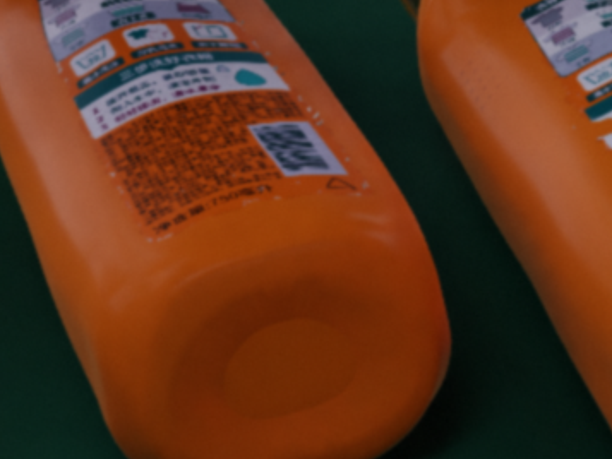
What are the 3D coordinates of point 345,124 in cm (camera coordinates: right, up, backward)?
(1.0, 2.6, -93.3)

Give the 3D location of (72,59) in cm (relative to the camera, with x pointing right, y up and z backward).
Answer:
(-6.0, 4.4, -97.1)

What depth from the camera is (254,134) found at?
36.00 inches

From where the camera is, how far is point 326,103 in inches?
37.13

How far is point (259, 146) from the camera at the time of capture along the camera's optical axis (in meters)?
0.91

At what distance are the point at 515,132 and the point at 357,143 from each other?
4.7 cm

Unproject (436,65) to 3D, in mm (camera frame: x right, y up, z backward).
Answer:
(34, 43, -1006)

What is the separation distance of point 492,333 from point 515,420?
0.142 ft

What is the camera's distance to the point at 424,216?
3.355 ft

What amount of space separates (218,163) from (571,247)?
0.281 feet

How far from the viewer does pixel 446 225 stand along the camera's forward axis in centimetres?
101.8

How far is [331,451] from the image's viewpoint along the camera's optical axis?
0.89 m

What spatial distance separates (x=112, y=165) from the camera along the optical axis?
0.92 metres

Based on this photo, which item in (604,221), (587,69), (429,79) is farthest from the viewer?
(429,79)

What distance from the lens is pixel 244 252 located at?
0.86 meters

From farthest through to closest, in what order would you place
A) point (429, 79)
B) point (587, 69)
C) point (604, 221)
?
point (429, 79) > point (587, 69) > point (604, 221)

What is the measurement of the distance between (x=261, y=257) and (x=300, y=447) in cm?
5.1

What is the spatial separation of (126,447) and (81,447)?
0.123 ft

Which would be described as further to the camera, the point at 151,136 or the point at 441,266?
the point at 441,266

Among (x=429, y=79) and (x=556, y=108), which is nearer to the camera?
(x=556, y=108)

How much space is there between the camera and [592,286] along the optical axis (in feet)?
2.88

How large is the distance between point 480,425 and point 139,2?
151 mm
